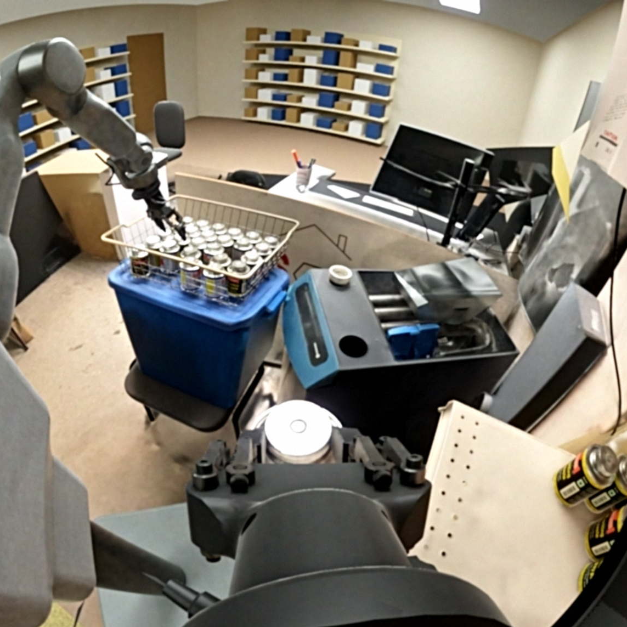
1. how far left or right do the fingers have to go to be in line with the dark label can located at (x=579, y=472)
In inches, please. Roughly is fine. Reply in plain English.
Lining my fingers up with the dark label can located at (x=579, y=472) takes a sideways move of 15 inches to the right.
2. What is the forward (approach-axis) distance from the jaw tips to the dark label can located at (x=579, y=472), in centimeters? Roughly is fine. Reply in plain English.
The forward distance from the fingertips along the gripper's pointing direction to the dark label can located at (x=579, y=472) is 9 centimeters.
